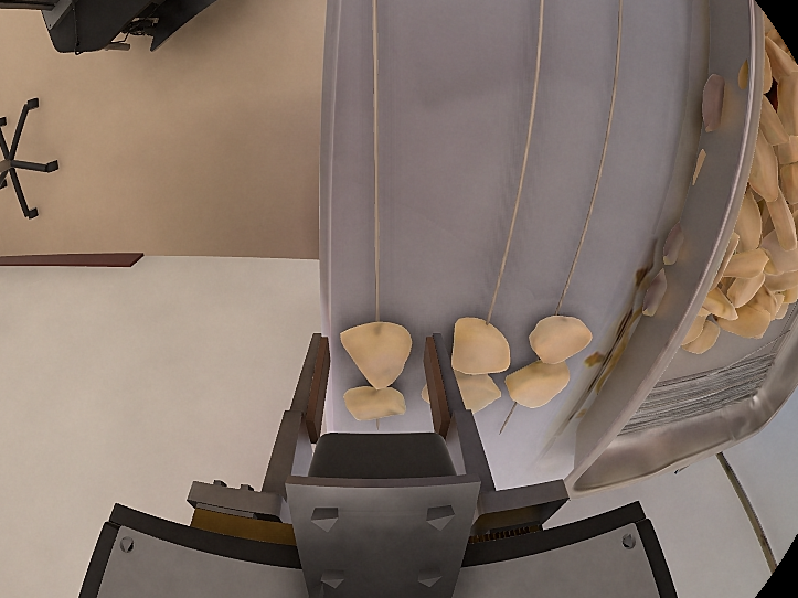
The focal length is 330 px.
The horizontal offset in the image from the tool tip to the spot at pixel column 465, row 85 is 3.2 cm right.
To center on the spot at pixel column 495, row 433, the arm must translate right.
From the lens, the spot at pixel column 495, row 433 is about 21.0 cm away.
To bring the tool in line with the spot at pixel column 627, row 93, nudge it right.
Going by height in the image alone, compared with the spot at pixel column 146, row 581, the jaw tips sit higher.
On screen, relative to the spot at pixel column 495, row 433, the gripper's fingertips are higher.
